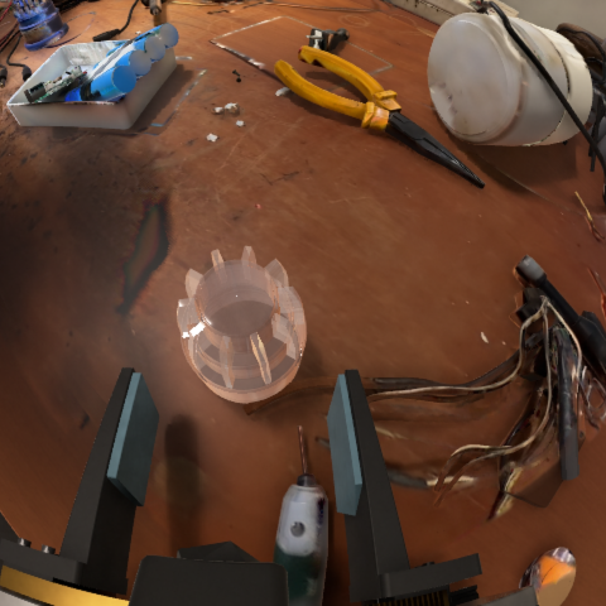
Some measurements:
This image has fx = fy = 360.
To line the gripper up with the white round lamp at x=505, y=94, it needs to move 14.3 cm right.
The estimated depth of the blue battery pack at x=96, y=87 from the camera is 18.3 cm.
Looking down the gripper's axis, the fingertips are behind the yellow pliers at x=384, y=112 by 15.7 cm.
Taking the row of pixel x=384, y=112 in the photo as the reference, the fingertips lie below it.
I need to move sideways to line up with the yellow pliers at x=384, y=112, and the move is 8.5 cm right.
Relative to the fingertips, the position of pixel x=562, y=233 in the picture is higher.
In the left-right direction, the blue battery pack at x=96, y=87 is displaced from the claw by 9.7 cm left.
